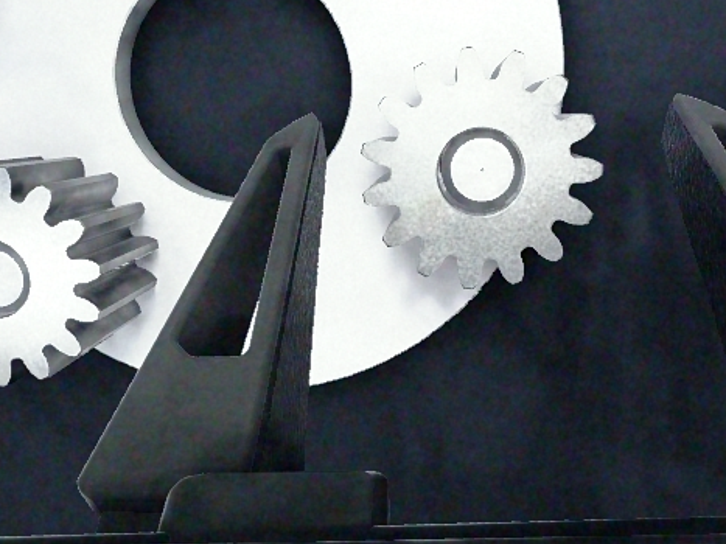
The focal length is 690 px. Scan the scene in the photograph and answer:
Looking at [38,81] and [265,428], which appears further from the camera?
[38,81]

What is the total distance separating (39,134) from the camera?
15.3cm

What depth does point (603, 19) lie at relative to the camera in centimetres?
14.1

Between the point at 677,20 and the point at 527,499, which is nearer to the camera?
the point at 677,20

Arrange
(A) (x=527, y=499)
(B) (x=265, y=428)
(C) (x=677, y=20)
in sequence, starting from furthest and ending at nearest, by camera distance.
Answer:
(A) (x=527, y=499) → (C) (x=677, y=20) → (B) (x=265, y=428)

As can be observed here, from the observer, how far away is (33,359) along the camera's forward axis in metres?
0.135

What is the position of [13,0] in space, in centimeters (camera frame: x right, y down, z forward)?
(-7.2, -5.6, 14.7)

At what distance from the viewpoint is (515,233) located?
120mm

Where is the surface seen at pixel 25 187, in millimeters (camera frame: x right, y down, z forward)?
(-62, -16, 132)

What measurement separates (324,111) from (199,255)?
4.2 cm

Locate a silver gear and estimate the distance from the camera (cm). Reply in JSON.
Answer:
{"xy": [59, 221], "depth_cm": 13.3}

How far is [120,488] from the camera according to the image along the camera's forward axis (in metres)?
0.064

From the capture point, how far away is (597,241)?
0.152 m

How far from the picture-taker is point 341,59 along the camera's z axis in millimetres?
149

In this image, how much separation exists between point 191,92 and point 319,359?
0.066m

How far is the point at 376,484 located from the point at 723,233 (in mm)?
63

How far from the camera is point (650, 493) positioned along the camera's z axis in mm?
163

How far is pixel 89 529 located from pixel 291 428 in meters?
0.128
